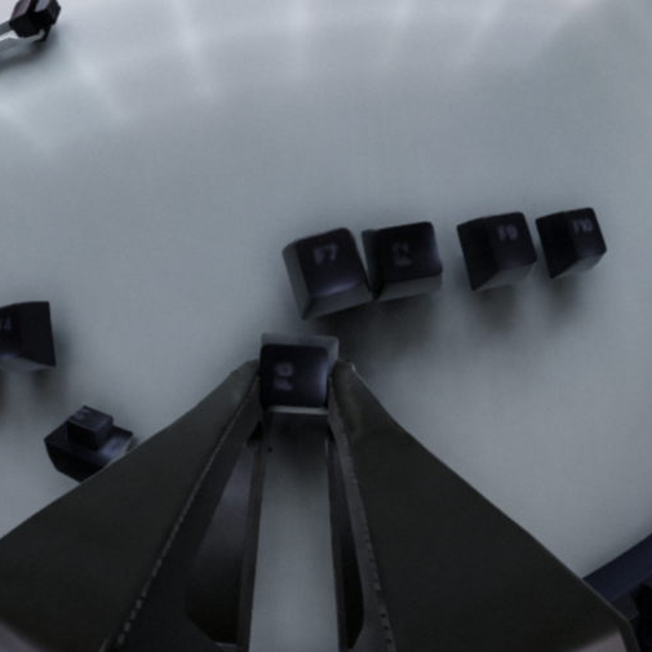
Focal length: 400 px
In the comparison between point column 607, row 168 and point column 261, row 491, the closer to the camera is point column 261, row 491.
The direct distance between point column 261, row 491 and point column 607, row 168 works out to 14.6 centimeters.
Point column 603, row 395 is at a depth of 10.4 centimeters.
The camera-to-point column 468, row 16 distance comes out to 10.6 centimeters.
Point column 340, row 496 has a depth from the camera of 7.3 centimeters.
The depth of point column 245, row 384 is 7.2 centimeters.
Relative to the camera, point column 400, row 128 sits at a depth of 10.1 centimeters.
